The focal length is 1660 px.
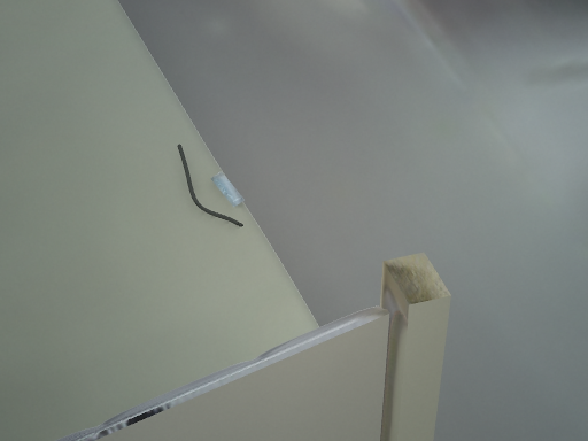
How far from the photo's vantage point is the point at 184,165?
221.5 cm

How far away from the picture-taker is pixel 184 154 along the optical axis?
2230mm

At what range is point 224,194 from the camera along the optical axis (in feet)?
7.17

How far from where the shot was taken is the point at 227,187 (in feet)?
7.17

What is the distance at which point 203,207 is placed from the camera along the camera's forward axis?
2.17 m

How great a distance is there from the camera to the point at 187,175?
86.77 inches

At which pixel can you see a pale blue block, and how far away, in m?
(229,193), 2.181 m
